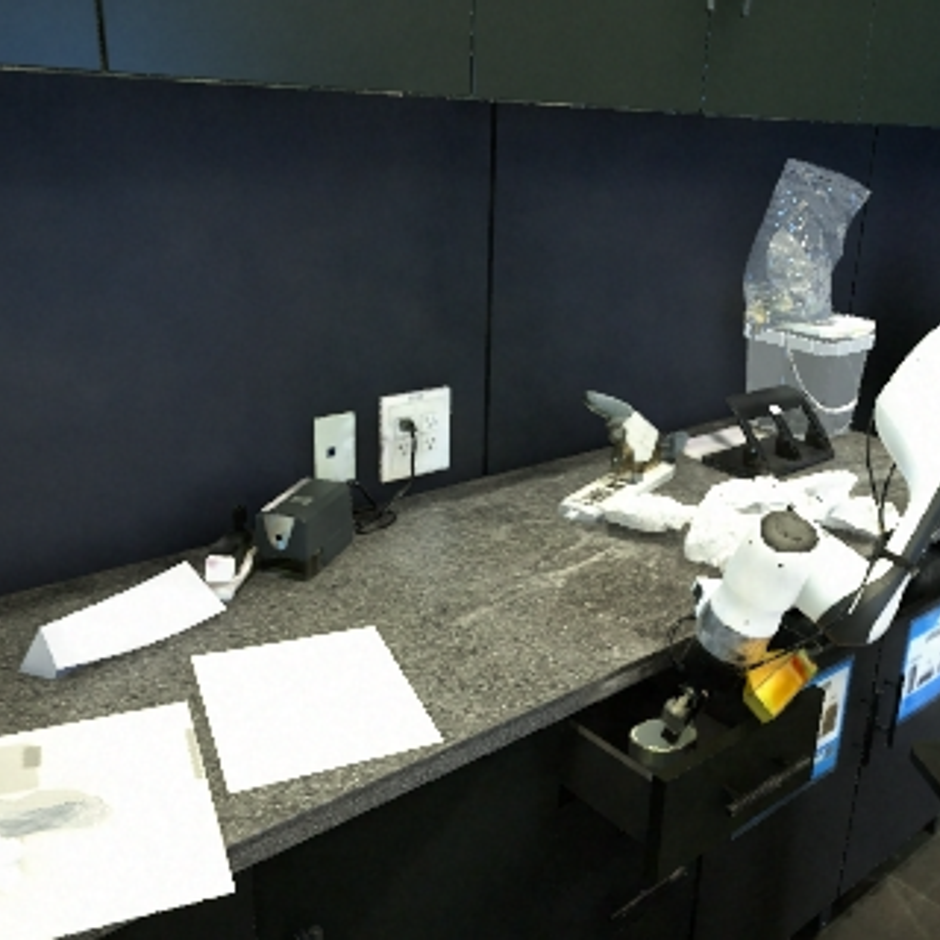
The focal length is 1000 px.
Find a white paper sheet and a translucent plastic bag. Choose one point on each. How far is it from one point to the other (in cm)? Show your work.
White paper sheet: at (356, 709), depth ≈ 111.4 cm
Translucent plastic bag: at (823, 207), depth ≈ 210.6 cm
Offset across the image ≈ 112.6 cm
Depth offset = 210.6 − 111.4 = 99.2 cm
Straight-line distance = √(offset across the image² + depth offset²) = √(112.6² + 99.2²) = 150.1 cm
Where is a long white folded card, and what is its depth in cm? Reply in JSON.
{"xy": [136, 615], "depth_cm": 122.3}
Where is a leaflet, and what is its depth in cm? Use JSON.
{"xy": [154, 818], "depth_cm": 92.9}
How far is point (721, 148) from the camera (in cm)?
203.2
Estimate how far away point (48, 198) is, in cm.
122.3
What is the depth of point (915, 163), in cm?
254.9
